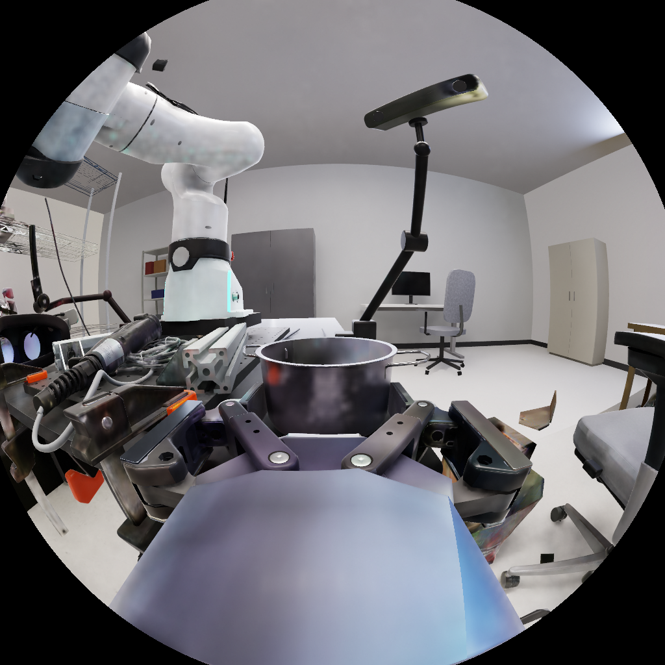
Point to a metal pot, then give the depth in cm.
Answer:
(327,389), 12.3 cm

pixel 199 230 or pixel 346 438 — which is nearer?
pixel 346 438

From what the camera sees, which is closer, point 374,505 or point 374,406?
point 374,505

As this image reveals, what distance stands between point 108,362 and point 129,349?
0.045 meters

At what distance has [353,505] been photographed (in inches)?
1.09

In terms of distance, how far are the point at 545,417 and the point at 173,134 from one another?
95.5cm

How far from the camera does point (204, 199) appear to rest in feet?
1.125

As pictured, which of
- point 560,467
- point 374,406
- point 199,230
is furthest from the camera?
point 560,467

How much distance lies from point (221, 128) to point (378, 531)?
0.500 meters

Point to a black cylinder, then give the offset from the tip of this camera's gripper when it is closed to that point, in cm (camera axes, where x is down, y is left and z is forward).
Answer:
[108, 354], offset (-1.6, 24.2, 2.0)

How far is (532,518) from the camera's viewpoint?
50.8 centimetres

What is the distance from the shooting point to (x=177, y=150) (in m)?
0.263

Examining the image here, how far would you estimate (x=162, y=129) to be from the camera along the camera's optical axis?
0.210 m

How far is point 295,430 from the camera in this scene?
13.3cm

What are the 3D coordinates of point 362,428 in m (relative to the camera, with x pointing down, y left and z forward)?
(0.056, -0.018, 0.134)

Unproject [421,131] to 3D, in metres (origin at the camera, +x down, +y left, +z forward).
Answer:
(-0.253, -0.111, 0.220)

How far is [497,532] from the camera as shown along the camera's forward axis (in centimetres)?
39.6

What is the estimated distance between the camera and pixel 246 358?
0.321 meters

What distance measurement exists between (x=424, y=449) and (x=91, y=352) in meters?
0.310
